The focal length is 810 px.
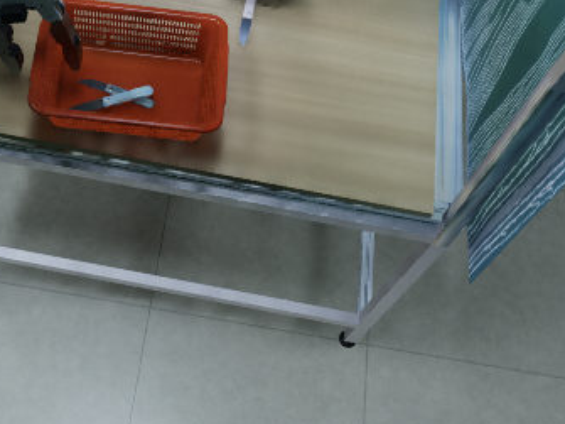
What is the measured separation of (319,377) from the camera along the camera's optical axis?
2168mm

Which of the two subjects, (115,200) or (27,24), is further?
(115,200)

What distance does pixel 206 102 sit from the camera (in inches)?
60.10

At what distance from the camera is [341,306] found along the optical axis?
2.27 meters

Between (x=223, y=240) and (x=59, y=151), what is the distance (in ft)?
2.81

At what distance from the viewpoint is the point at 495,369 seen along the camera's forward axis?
89.89 inches

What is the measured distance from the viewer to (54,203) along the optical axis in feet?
7.31

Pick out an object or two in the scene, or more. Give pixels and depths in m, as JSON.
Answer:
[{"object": "red plastic basket", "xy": [191, 80], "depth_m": 1.594}]

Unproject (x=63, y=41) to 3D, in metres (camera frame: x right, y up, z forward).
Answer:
(-0.391, 0.305, 1.398)

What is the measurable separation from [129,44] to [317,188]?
18.97 inches

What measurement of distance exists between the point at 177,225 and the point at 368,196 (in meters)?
0.85

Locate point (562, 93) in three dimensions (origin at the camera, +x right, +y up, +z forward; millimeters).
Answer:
(390, 167, 1184)

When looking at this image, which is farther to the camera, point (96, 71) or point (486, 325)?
point (486, 325)

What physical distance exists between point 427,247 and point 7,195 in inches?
47.51

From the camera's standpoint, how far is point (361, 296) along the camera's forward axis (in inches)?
83.25

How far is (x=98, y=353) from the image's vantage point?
207.0 cm

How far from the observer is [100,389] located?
6.664 feet

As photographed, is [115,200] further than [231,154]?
Yes
